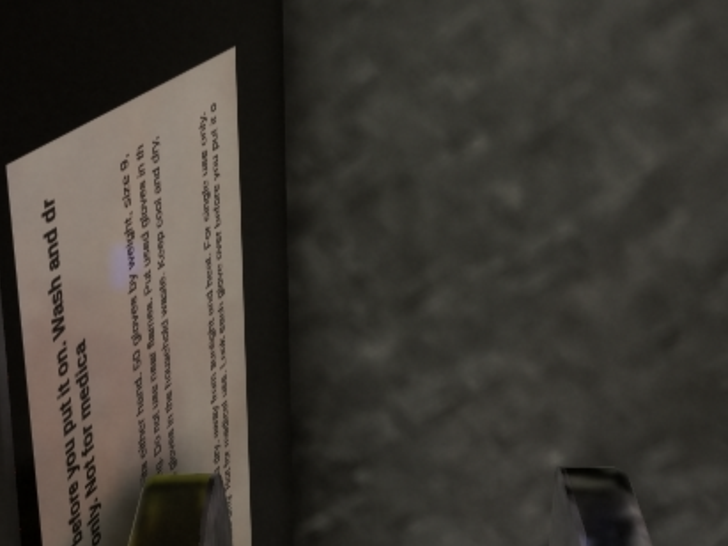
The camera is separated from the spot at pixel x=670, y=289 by 0.14 m.
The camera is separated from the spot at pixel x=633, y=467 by 0.15 m.
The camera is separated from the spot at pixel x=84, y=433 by 0.12 m.
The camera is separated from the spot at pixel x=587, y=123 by 0.14 m.
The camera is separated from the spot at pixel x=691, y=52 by 0.13 m.
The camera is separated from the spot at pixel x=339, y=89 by 0.15 m.
